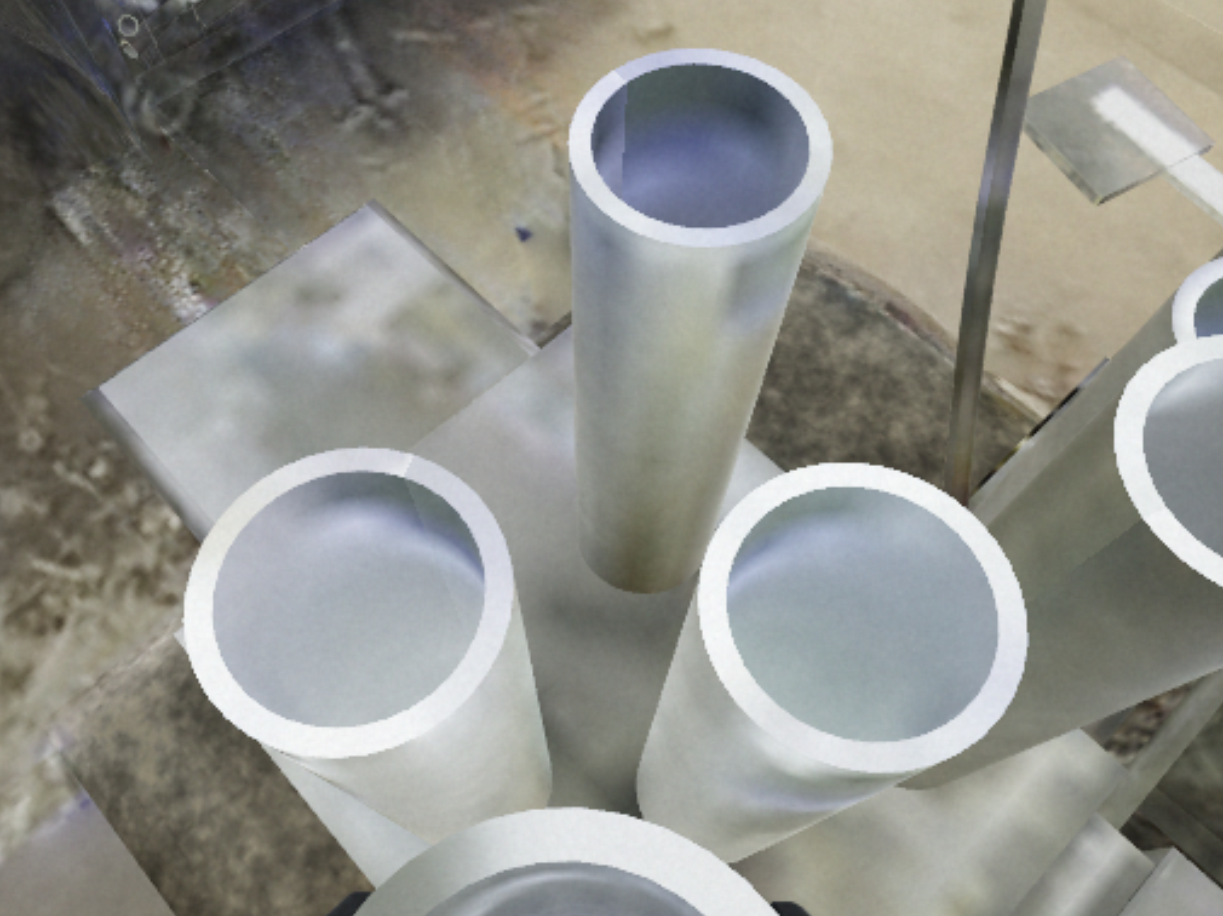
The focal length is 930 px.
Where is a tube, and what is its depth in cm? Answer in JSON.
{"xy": [415, 699], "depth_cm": 24.7}
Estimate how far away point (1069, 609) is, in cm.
15.6
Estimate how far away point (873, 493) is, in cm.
13.5
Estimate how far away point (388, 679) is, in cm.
22.2
